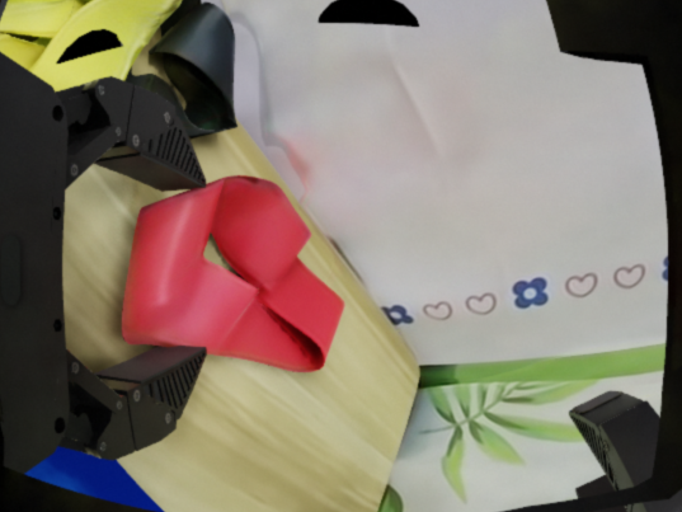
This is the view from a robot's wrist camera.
How far back from the lens is the red resistance band at pixel (288, 332)? Roughly is fine. Answer in a sentence.

The depth of the red resistance band at pixel (288, 332) is 26 cm.

Compare the depth of the point at (43, 278) and the point at (531, 122); which is closer to the camera? Answer in a sentence.

Measured from the camera, the closer of the point at (43, 278) and the point at (531, 122) is the point at (43, 278).

Please tell me the depth of the point at (455, 221) as seen from the camera. Roughly is fine. Answer in a sentence.

From the viewpoint of this photo, the point at (455, 221) is 27 cm away.

Identify the one closer to the camera: the point at (285, 254) or the point at (536, 70). Answer in a sentence.

Of the point at (285, 254) and the point at (536, 70), the lower depth value goes to the point at (536, 70).

please estimate depth for the point at (240, 243)
Roughly is fine. Answer in a sentence.

The distance from the camera to the point at (240, 243) is 24 cm.

How far is it from the point at (624, 146) over to the red resistance band at pixel (288, 332)? Roughly is fine. Answer in a sentence.

The point at (624, 146) and the red resistance band at pixel (288, 332) are 25 cm apart.

What's the distance to the point at (624, 146) from the camera position? Roughly is fine. Answer in a sentence.

Relative to the camera, the point at (624, 146) sits at a depth of 17 cm.

